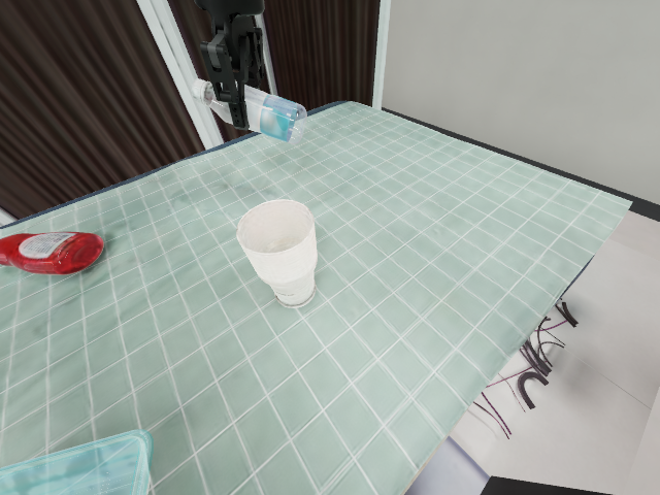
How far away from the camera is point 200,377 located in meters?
0.276

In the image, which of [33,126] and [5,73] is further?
[33,126]

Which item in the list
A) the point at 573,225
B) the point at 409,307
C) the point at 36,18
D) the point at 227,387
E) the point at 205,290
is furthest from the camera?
the point at 36,18

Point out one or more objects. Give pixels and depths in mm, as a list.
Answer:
- red ketchup bottle (45, 250): 355 mm
- clear plastic bottle (277, 126): 343 mm
- white cup (278, 261): 230 mm

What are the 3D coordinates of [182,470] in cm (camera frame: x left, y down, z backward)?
(13.7, 20.7, -22.5)

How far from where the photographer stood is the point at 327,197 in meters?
0.475

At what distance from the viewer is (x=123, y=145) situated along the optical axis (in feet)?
2.402

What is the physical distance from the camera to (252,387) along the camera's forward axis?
26.7cm

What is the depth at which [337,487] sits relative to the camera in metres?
0.213

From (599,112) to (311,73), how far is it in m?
1.616

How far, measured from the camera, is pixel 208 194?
1.643 feet

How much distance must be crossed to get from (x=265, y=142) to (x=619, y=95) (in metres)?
1.834

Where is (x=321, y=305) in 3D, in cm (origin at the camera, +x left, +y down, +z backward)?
(1.2, 7.8, -32.6)

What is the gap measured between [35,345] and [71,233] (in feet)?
0.556

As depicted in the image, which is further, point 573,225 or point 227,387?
point 573,225

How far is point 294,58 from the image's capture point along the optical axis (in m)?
0.834

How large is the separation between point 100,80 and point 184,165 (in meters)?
0.341

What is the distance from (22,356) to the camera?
0.991 feet
